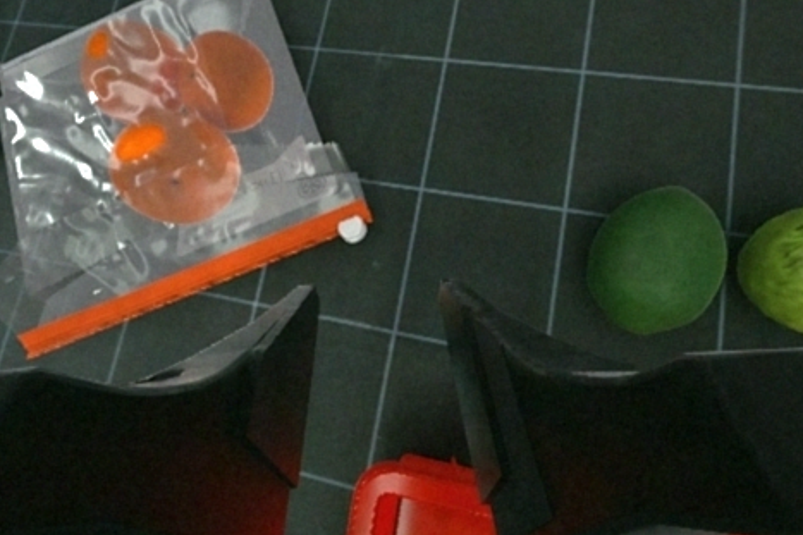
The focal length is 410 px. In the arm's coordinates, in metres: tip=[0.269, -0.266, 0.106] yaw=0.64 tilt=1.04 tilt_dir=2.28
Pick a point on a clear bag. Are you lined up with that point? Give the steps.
Clear bag: at (97, 255)
Going straight down, the gripper lands at: (414, 294)
Gap right in the picture: about -0.205 m
Gap up in the picture: about 0.036 m
Picture right, in the arm's axes = (cos(yaw), sin(yaw)) = (cos(0.64), sin(0.64)) = (0.802, 0.597)
Picture up, in the arm's axes = (-sin(yaw), cos(yaw)) = (-0.597, 0.802)
Move = gap right * picture right + gap up * picture up = -0.205 * (0.802, 0.597) + 0.036 * (-0.597, 0.802) = (-0.186, -0.094) m
New position = tip + move = (0.269, -0.266) + (-0.186, -0.094) = (0.083, -0.360) m
Length of the move = sqrt((-0.186)^2 + (-0.094)^2) = 0.208 m
Lined up (within 0.02 m)? 0.208 >= 0.02, so no
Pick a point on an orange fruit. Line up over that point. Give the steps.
Orange fruit: at (141, 143)
Going straight down, the gripper lands at: (414, 294)
Gap right in the picture: about -0.162 m
Gap up in the picture: about 0.102 m
Picture right, in the arm's axes = (cos(yaw), sin(yaw)) = (cos(0.64), sin(0.64)) = (0.802, 0.597)
Picture up, in the arm's axes = (-sin(yaw), cos(yaw)) = (-0.597, 0.802)
Move = gap right * picture right + gap up * picture up = -0.162 * (0.802, 0.597) + 0.102 * (-0.597, 0.802) = (-0.191, -0.015) m
New position = tip + move = (0.269, -0.266) + (-0.191, -0.015) = (0.078, -0.281) m
Length of the move = sqrt((-0.191)^2 + (-0.015)^2) = 0.192 m
Already lined up (within 0.02 m)? 0.192 >= 0.02, so no
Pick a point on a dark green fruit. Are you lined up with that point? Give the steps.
Dark green fruit: at (633, 262)
Going straight down, the gripper lands at: (414, 294)
Gap right in the picture: about 0.127 m
Gap up in the picture: about 0.008 m
Picture right, in the arm's axes = (cos(yaw), sin(yaw)) = (cos(0.64), sin(0.64)) = (0.802, 0.597)
Picture up, in the arm's axes = (-sin(yaw), cos(yaw)) = (-0.597, 0.802)
Move = gap right * picture right + gap up * picture up = 0.127 * (0.802, 0.597) + 0.008 * (-0.597, 0.802) = (0.097, 0.082) m
New position = tip + move = (0.269, -0.266) + (0.097, 0.082) = (0.366, -0.184) m
Length of the move = sqrt(0.097^2 + 0.082^2) = 0.127 m
Lined up (within 0.02 m)? 0.127 >= 0.02, so no
